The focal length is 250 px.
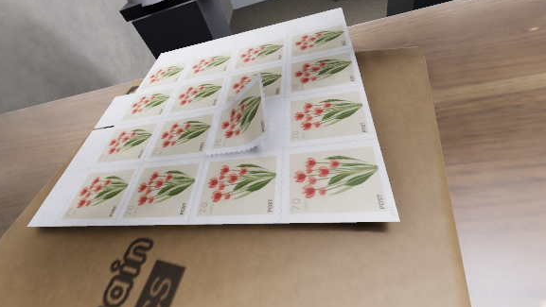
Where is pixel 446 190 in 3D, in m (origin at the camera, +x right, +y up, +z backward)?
(0.039, -0.008, -0.063)

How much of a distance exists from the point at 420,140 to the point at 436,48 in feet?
0.540

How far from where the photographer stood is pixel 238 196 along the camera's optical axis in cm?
6.7

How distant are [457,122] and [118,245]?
0.175 m

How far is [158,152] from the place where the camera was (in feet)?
0.282

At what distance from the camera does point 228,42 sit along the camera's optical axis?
0.124 metres

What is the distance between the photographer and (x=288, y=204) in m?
0.063

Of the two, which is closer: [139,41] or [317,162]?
[317,162]

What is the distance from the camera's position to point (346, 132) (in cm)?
7.2

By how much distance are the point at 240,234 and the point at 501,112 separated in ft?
0.540

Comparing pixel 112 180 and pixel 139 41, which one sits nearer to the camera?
pixel 112 180

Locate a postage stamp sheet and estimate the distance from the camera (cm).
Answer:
(118, 175), 8.4 cm

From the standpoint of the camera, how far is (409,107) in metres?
0.078

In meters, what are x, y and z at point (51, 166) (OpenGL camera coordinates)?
(-0.214, -0.013, -0.225)

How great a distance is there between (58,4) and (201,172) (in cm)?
105.1

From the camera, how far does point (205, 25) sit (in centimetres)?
45.9

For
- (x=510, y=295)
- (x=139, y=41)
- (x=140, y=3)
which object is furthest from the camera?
(x=139, y=41)

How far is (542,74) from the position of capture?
15.9cm

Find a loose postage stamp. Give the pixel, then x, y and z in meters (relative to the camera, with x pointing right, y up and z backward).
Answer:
(228, 132), at (-0.015, 0.007, -0.082)
